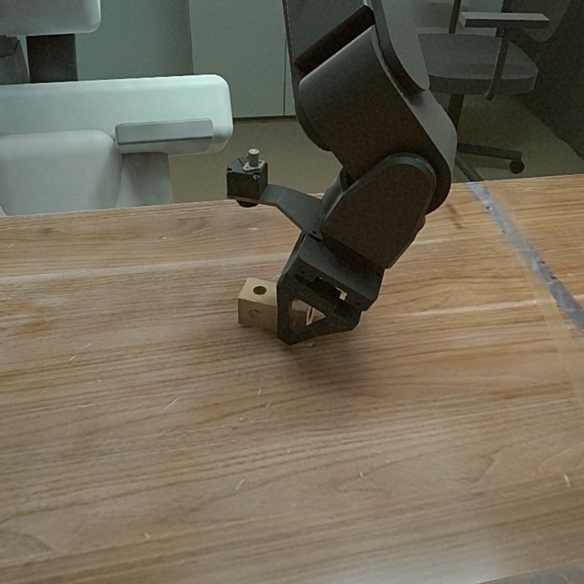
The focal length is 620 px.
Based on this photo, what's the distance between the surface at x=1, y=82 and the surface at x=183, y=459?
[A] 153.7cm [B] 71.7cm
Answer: B
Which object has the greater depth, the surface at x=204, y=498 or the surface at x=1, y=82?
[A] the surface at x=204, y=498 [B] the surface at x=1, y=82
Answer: B
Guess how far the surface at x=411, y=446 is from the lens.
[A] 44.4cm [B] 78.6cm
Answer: A
